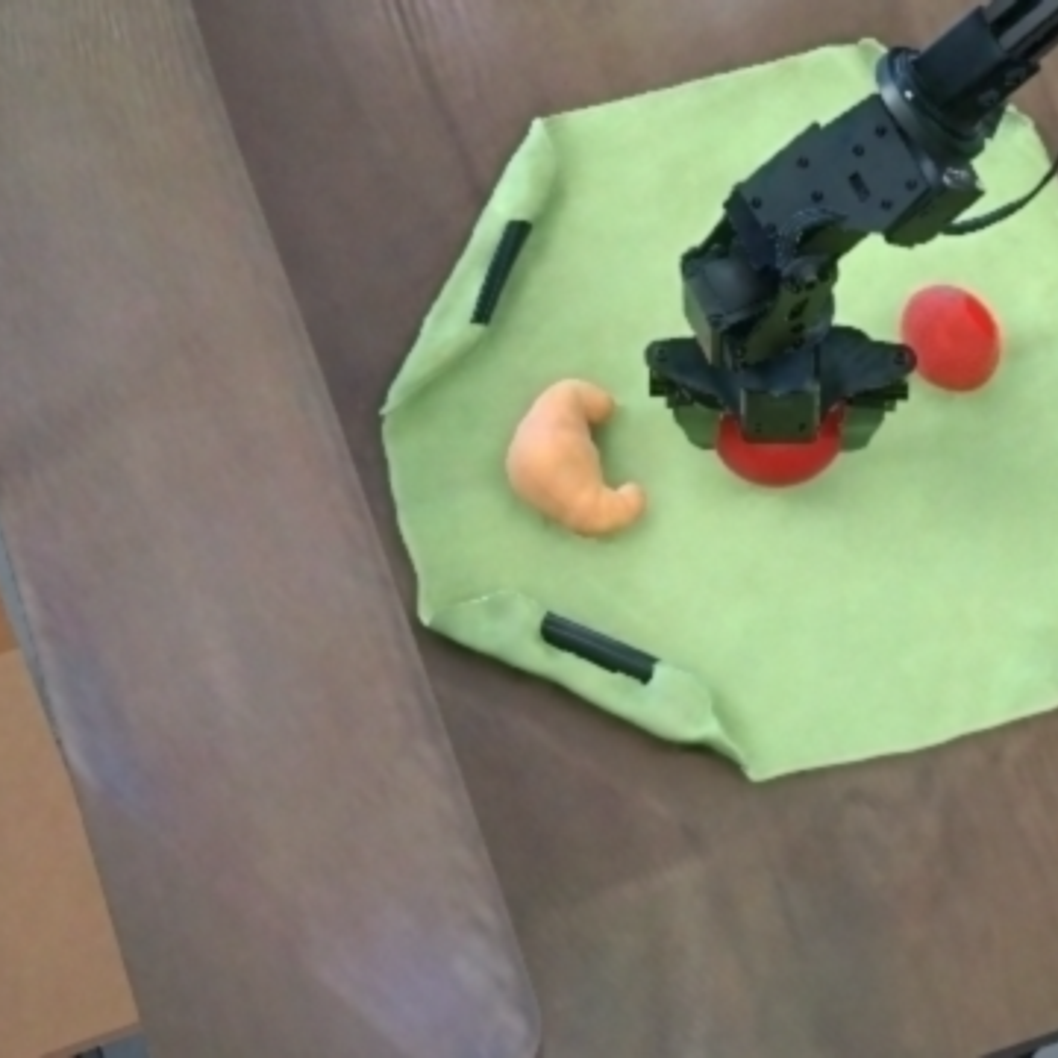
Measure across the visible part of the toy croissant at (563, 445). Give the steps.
Physical size ≈ 6.2 cm
Edge pixels: (545, 391), (594, 537)
Apparent size = √((594 - 545)² + (537 - 391)²) = 154 px
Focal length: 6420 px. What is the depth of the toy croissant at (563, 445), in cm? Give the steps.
Distance from the camera = focal length × physical size / apparent size = 6420 × 6.2 / 154 = 258.5 cm
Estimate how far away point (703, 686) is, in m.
2.436
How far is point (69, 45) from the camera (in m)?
2.419
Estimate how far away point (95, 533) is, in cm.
233.5
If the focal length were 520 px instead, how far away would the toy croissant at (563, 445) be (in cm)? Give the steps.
Distance from the camera = focal length × physical size / apparent size = 520 × 6.2 / 154 = 20.9 cm
